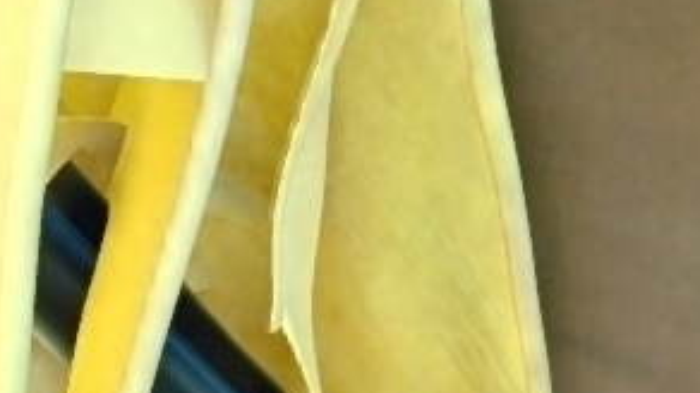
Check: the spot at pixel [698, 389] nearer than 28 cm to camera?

Yes

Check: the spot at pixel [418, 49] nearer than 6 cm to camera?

No

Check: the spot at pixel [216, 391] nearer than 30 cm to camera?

Yes

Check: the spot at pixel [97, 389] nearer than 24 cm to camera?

Yes

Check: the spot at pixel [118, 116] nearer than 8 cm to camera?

No

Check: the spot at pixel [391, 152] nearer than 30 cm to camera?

Yes

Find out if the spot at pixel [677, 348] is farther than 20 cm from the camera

No

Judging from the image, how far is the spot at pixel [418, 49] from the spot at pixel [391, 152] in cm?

About 1.1 cm

